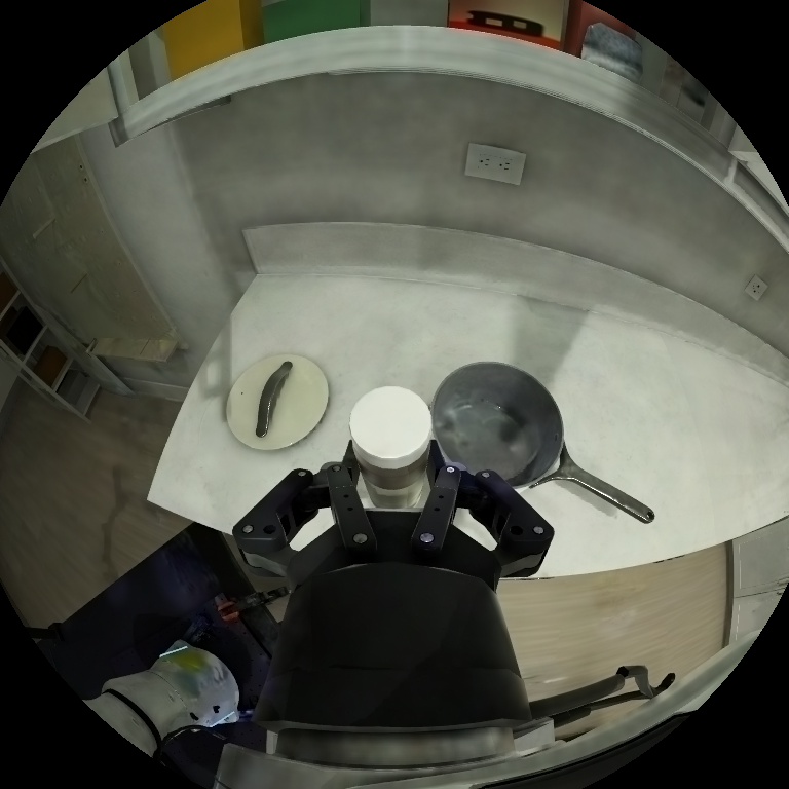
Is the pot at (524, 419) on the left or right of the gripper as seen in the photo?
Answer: right
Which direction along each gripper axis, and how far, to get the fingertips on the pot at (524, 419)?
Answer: 23.2 cm right, 9.7 cm down, 27.7 cm forward
